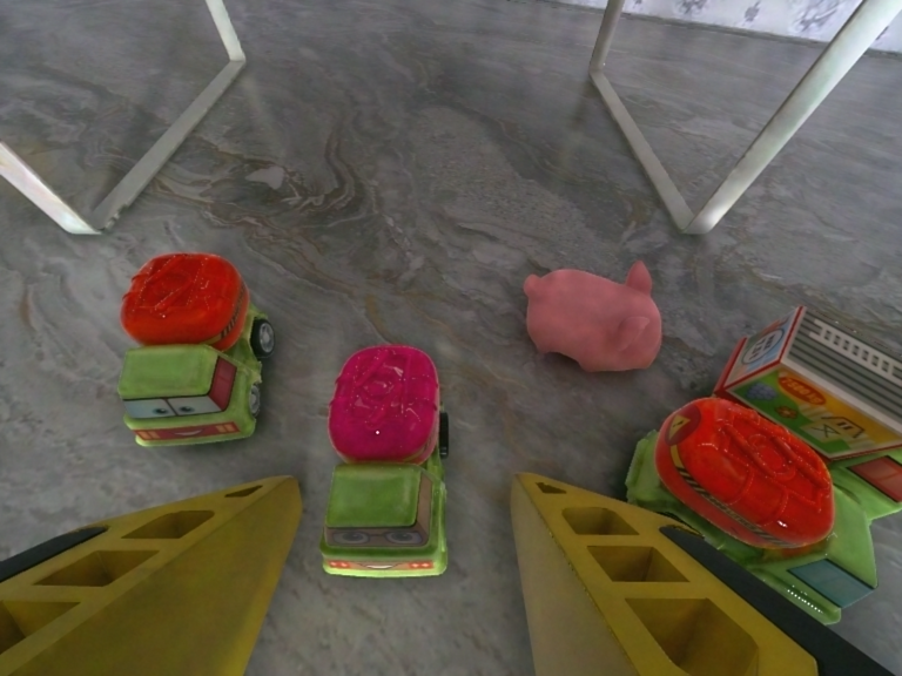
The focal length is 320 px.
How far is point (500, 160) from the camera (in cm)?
19.2
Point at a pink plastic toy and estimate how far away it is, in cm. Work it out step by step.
Location: (600, 330)
Endpoints: (588, 272), (599, 370)
Apparent size = √((599 − 588)² + (370 − 272)²) = 99 px
Real size ≈ 3.3 cm
Distance = focal length × real size / apparent size = 320 × 3.3 / 99 = 10.7 cm
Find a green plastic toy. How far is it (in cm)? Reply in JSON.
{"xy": [385, 488], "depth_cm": 6.6}
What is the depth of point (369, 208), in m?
0.164
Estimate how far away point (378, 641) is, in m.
0.077
